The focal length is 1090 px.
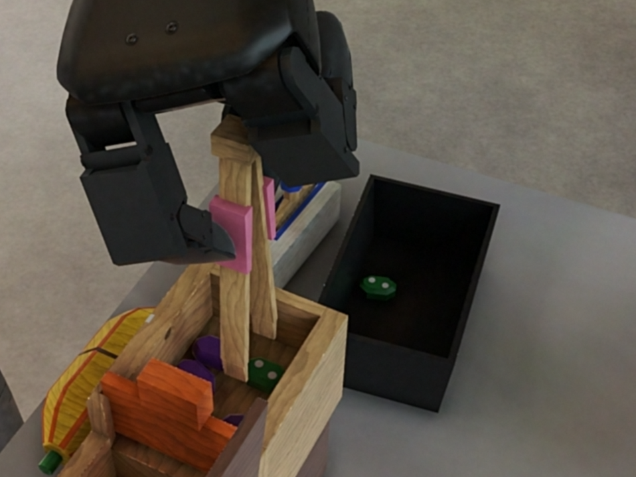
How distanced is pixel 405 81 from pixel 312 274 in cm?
137.1

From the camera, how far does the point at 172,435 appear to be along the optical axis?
0.465 meters

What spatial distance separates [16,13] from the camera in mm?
2125

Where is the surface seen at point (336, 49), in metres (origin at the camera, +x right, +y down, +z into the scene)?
(0.007, -0.067, 0.386)

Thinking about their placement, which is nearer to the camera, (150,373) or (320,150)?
(320,150)

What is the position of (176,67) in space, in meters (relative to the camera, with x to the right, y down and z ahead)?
(-0.044, -0.053, 0.338)

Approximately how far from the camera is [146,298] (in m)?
0.671

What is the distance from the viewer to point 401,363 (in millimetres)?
591

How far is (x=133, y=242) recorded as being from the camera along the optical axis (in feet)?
1.229

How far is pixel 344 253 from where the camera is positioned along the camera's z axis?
0.634 m

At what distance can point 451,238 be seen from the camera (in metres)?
0.687

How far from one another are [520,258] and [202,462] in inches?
12.10

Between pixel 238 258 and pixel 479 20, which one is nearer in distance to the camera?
pixel 238 258

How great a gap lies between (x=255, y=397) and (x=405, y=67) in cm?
160.1

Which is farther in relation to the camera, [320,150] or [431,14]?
[431,14]

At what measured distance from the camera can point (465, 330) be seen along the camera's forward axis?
661 mm

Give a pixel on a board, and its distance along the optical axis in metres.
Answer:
(159,411), 0.449 metres

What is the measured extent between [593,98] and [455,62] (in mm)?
262
